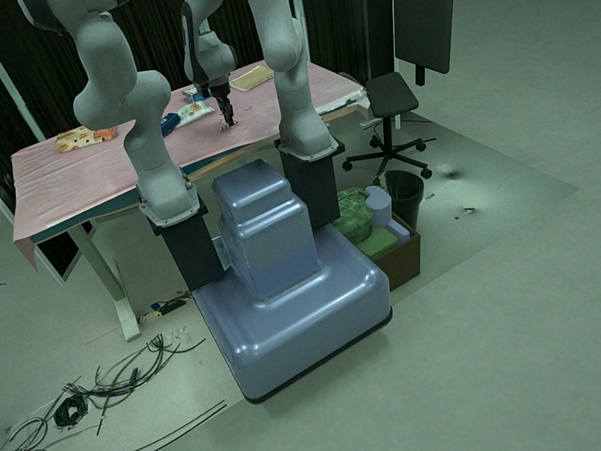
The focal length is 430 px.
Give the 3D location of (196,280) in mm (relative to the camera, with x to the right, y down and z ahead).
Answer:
(-369, 194, 1532)

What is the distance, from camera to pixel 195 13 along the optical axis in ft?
4.290

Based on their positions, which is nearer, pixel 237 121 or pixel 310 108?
pixel 310 108

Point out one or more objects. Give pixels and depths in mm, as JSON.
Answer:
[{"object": "white green snack bag", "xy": [196, 108], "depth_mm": 1855}, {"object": "orange yellow snack box", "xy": [85, 135], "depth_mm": 1813}, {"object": "brown spiral notebook", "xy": [256, 78], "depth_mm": 2070}]

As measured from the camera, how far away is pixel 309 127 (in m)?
1.403

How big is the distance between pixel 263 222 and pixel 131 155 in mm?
426

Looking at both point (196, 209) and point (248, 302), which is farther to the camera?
point (248, 302)

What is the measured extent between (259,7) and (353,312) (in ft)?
3.218

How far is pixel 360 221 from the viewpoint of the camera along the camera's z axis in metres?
1.750

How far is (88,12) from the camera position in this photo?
0.885 m

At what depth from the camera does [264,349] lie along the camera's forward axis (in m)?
1.349

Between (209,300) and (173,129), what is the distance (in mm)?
759

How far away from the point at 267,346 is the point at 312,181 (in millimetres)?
590

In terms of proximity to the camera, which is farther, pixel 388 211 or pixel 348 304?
pixel 388 211

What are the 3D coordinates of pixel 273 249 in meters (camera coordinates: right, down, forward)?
(-0.085, 0.077, 1.373)

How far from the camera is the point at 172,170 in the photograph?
1.301 m

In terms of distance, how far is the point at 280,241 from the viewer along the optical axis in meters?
1.371

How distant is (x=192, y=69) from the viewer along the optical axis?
4.650 feet
